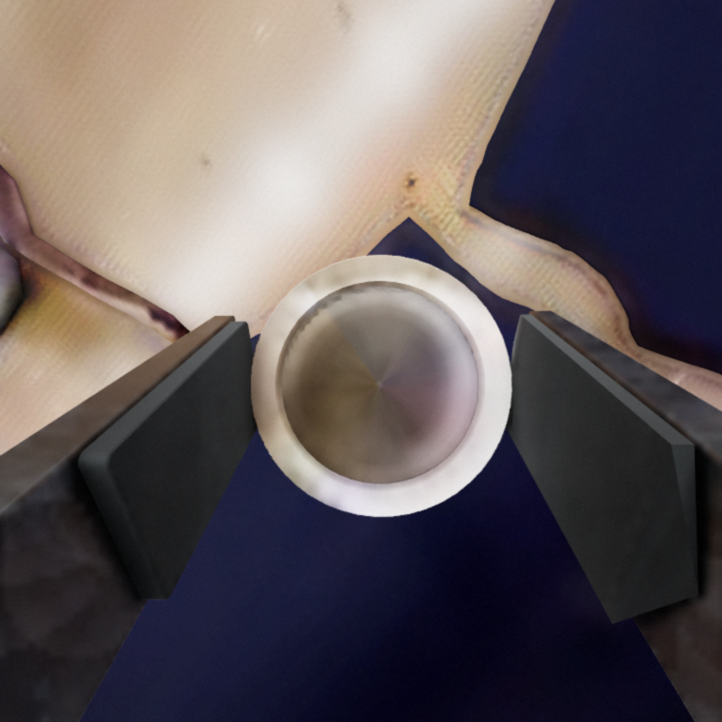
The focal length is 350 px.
Robot: what's my move to the thin brownish strip located at (13, 213) in my own frame, on all axes?
=> Left: 21.9 centimeters / up: 2.2 centimeters / forward: 15.4 centimeters
